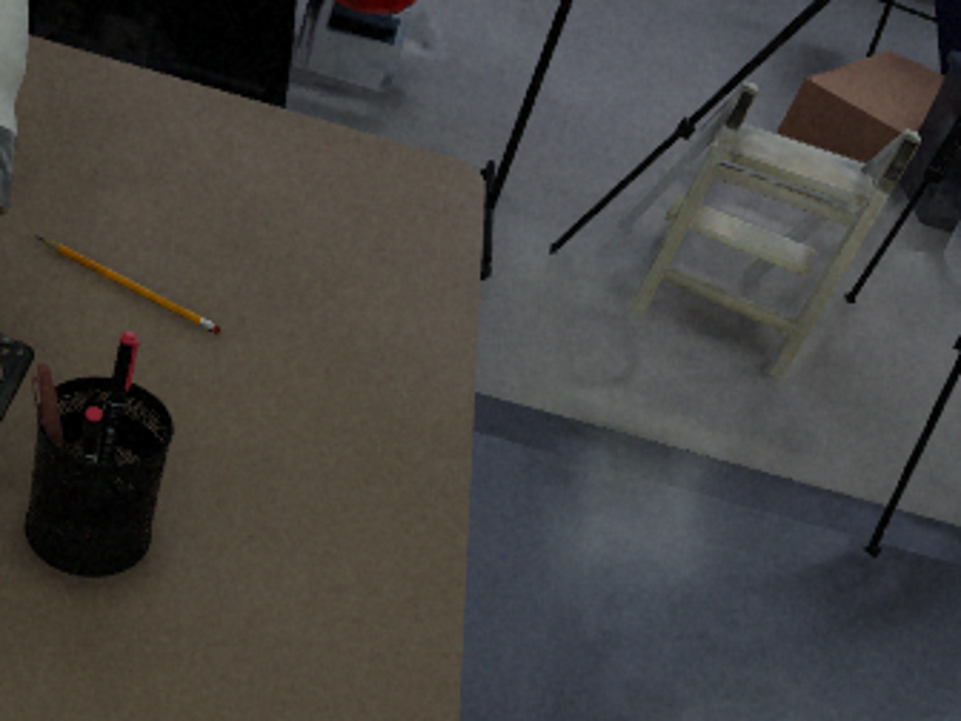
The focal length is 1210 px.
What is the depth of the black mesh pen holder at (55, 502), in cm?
74.1
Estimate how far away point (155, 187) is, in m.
1.14
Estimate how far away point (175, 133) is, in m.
1.22
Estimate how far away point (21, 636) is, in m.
0.73
